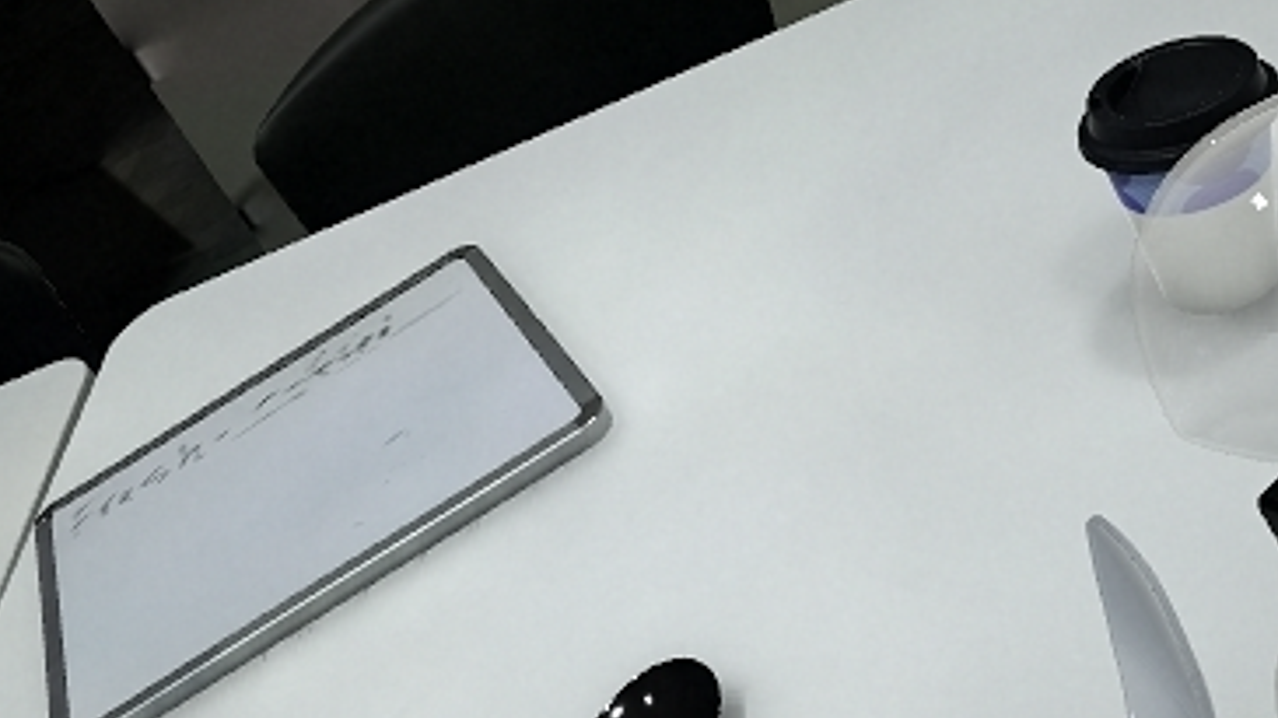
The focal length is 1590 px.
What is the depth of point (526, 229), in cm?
109.6
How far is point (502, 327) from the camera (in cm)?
98.5
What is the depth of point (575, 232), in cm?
105.8
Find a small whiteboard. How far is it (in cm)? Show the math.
Location: (344, 404)
Edge pixels: (45, 649), (549, 331)
Apparent size = √((549 - 45)² + (649 - 331)²) = 596 px
Real size ≈ 35.7 cm
Depth = focal length · real size / apparent size = 1590 · 35.7 / 596 = 95.2 cm
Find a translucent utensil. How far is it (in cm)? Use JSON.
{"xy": [1153, 695], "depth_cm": 41.8}
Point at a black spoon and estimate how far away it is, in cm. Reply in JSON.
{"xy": [681, 691], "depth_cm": 67.9}
